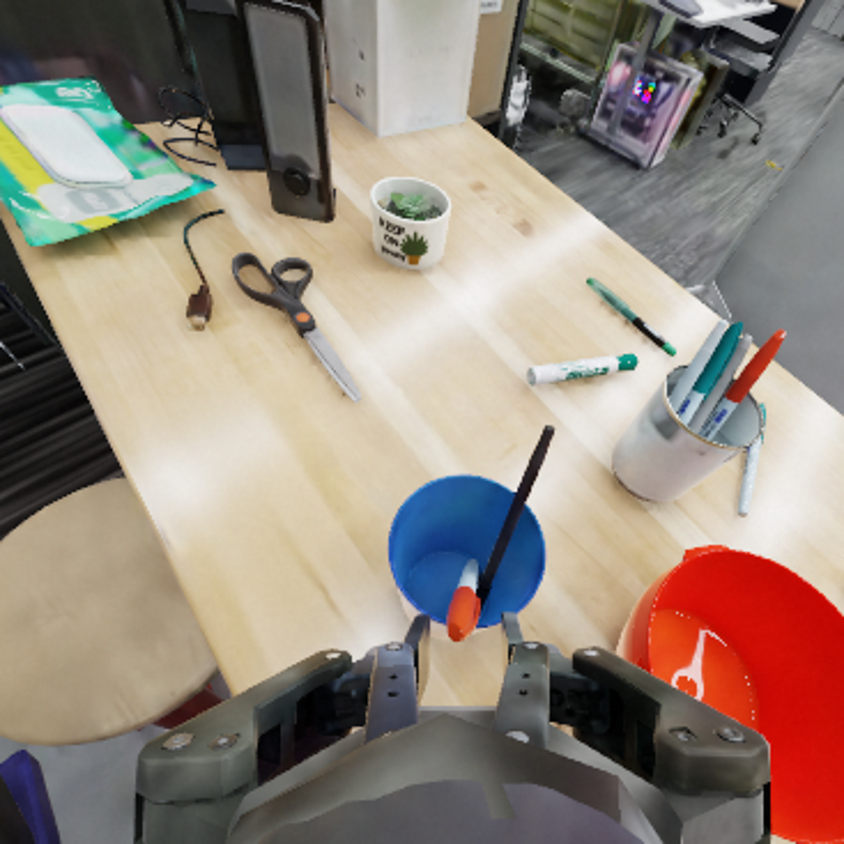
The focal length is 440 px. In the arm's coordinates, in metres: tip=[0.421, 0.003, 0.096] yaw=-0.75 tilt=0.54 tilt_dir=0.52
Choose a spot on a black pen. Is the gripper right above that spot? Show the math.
Black pen: pixel (502, 546)
Going straight down, the gripper lands at: (440, 665)
Error right in the image ≈ 0.025 m
Error up in the image ≈ 0.055 m
Image right, in the arm's axes = (cos(yaw), sin(yaw)) = (cos(-0.75), sin(-0.75)) = (0.732, -0.682)
Image up, in the arm's axes = (-sin(yaw), cos(yaw)) = (0.682, 0.732)
Move = error right × image right + error up × image up = 0.025 × (0.732, -0.682) + 0.055 × (0.682, 0.732) = (0.056, 0.023) m
Target = tip + move = (0.421, 0.003) + (0.056, 0.023) = (0.477, 0.026) m
Distance to move = √(0.056² + 0.023²) = 0.061 m
Lined up (within 0.02 m)? 0.061 ≥ 0.02, so no
